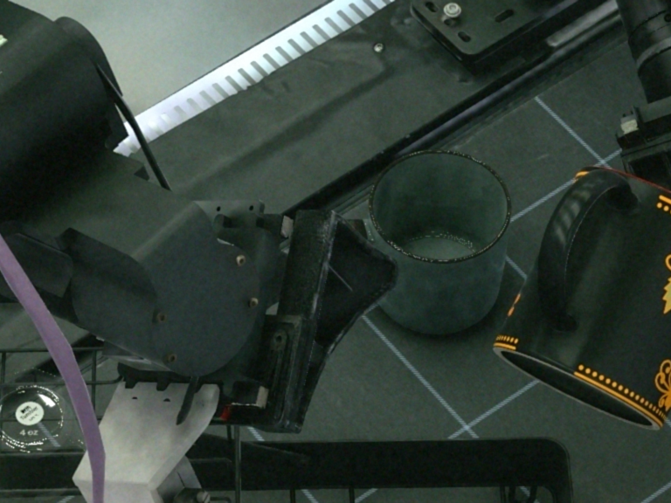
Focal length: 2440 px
Estimate how far from the lens the black wire dish rack at <334, 460> is. Report lengths in meters. Answer in JSON.
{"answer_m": 1.46}
Say the depth of pixel <439, 36>. Report lengths in meters. Answer in JSON.
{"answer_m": 1.69}
Pixel <206, 246> vs the grey green cup at <428, 195>: is the first one farther from the camera? Answer in JSON.
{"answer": false}
Compared with pixel <623, 49>, is pixel <245, 329> farther from the camera? Answer in JSON.
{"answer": false}
Of the two, pixel <209, 234> and pixel <449, 444>, which one is farther back? Answer in JSON.
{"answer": "pixel <449, 444>"}
Find the distance between pixel <306, 369> and the camera. Report lengths in meters. Answer in JSON.
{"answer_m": 1.08}
Length of the straight line joining pixel <209, 234> and the black wire dish rack at <334, 460> (meters)? Answer in JSON.
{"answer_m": 0.52}
